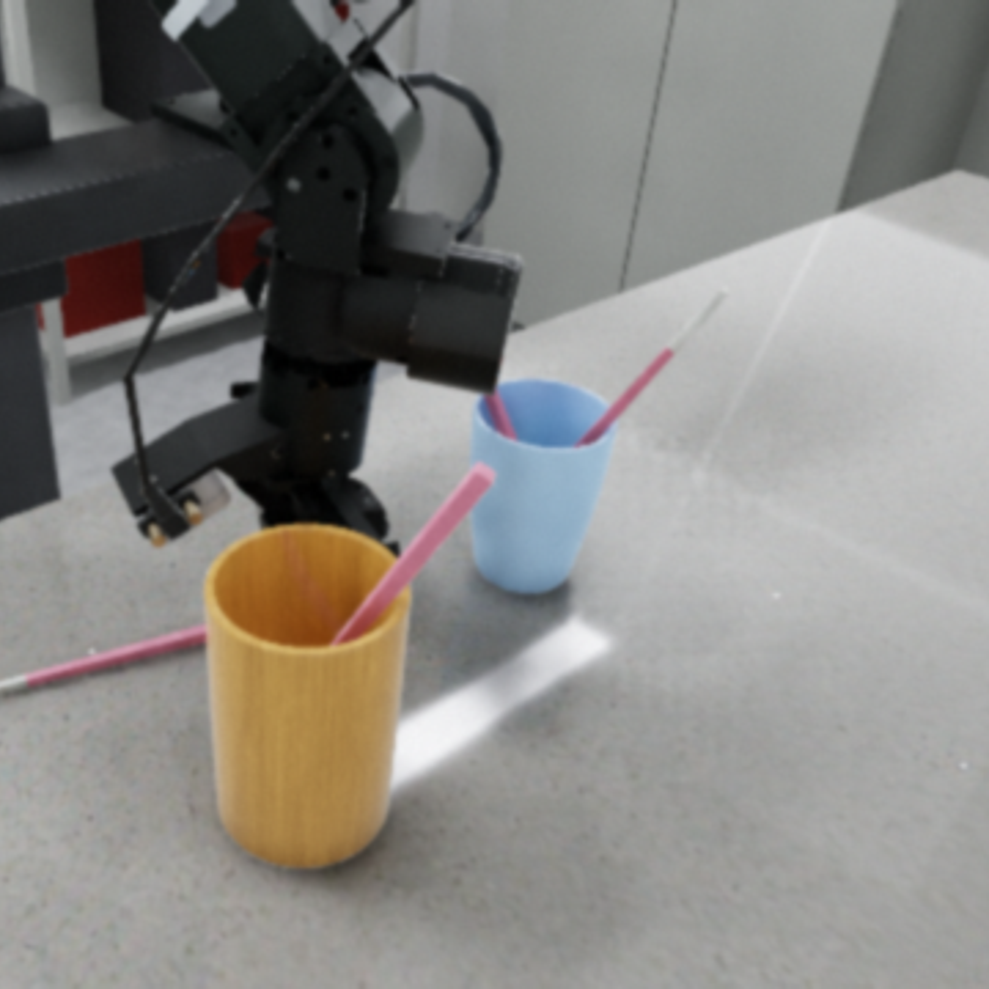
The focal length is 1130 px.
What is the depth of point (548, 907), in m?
0.48
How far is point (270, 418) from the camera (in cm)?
54.4
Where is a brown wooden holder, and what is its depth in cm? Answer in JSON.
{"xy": [276, 682], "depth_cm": 42.7}
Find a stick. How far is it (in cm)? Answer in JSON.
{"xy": [177, 638], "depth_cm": 60.1}
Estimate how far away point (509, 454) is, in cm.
59.4
